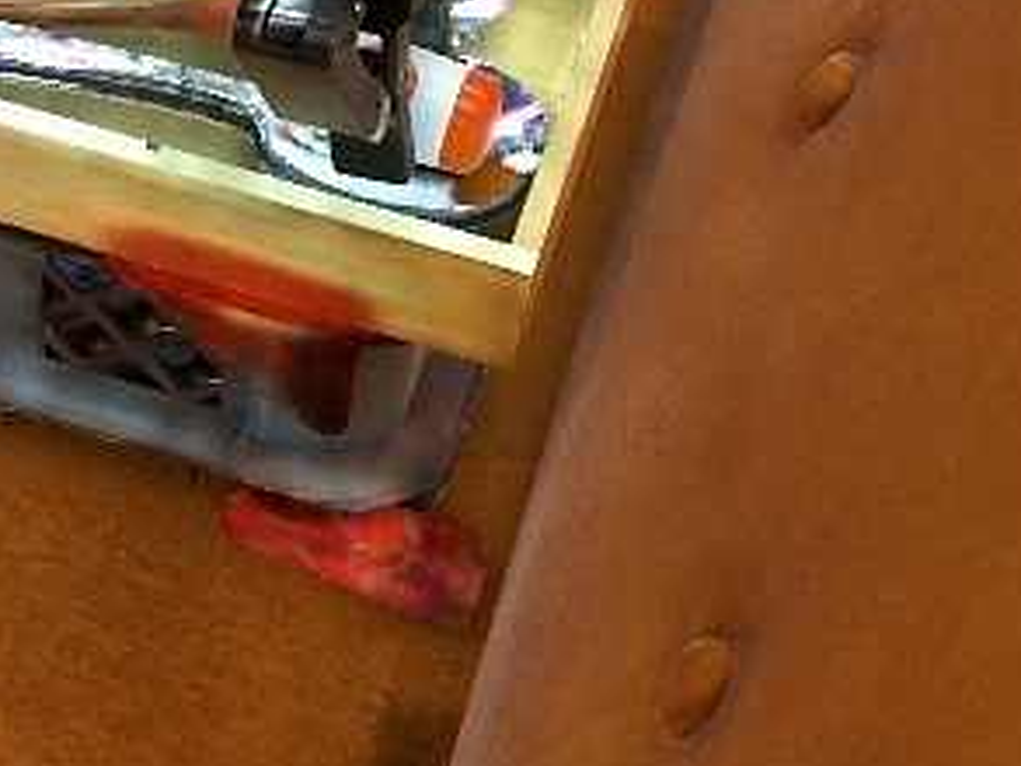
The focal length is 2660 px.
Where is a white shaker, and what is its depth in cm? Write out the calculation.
Location: (447, 123)
Opposite edges: (434, 166), (460, 63)
Span in the image = sqrt((460 - 434)^2 + (166 - 63)^2) = 106 px
Physical span: about 2.9 cm
Distance from the camera = focal length * physical span / span in the image = 2660 * 2.9 / 106 = 72.8 cm
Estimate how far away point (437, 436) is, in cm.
83.6
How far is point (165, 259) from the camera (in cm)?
75.3
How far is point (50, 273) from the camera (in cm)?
80.5
